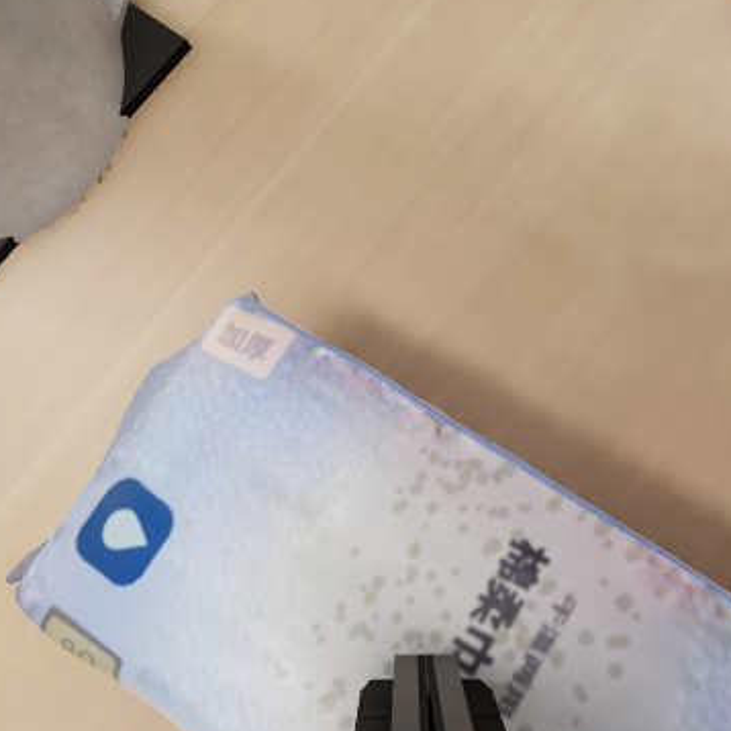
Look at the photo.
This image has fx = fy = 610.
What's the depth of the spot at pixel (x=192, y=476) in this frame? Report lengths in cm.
approx. 17.2 cm
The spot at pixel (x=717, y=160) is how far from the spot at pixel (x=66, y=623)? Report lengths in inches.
approx. 10.1 in
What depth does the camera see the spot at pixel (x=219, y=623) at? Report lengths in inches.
approx. 6.4 in
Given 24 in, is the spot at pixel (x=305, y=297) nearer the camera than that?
yes
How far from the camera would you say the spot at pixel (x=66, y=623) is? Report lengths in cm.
approx. 17.7 cm
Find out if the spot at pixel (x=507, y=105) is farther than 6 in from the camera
yes
